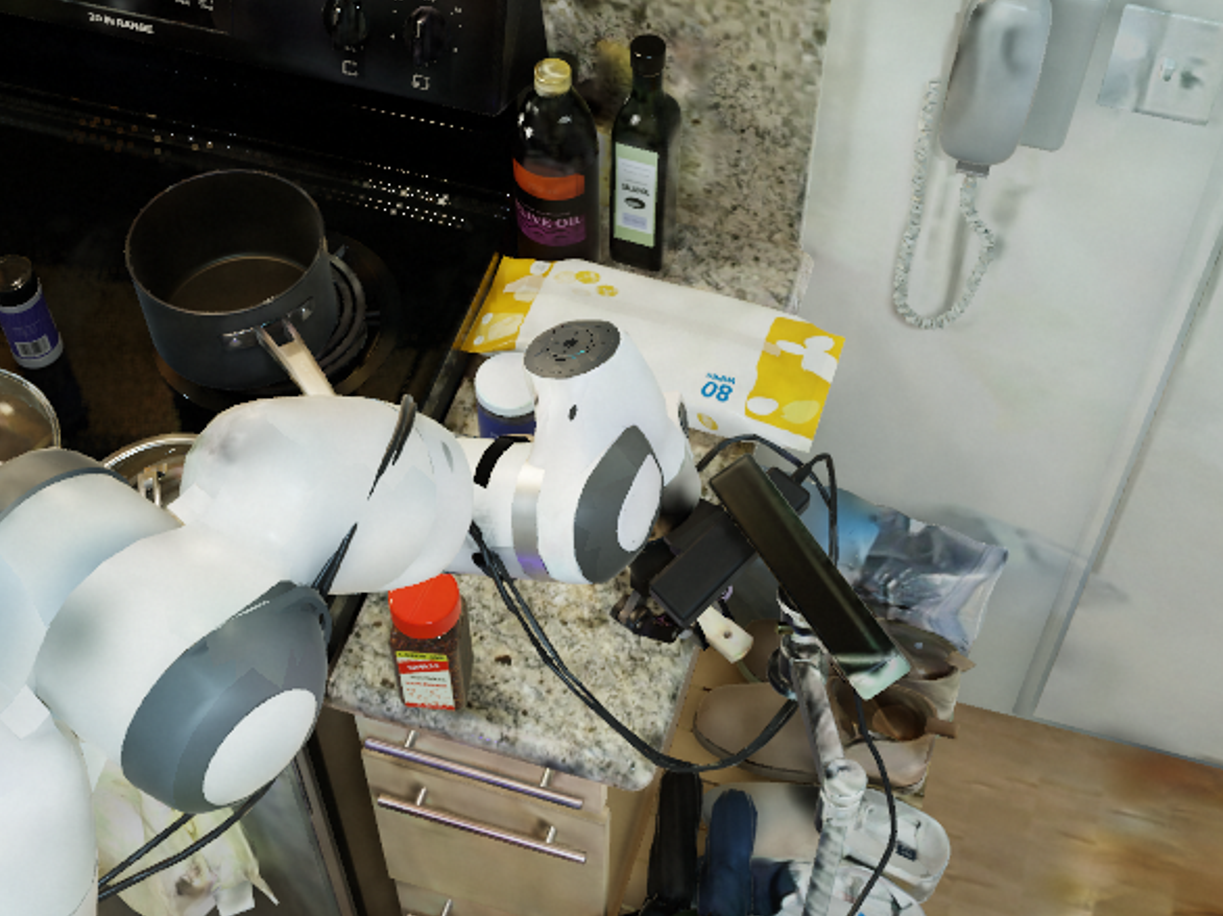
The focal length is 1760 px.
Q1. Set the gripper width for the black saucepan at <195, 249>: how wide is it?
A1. 0.18 m.

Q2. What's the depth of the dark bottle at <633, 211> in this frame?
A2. 1.70 m.

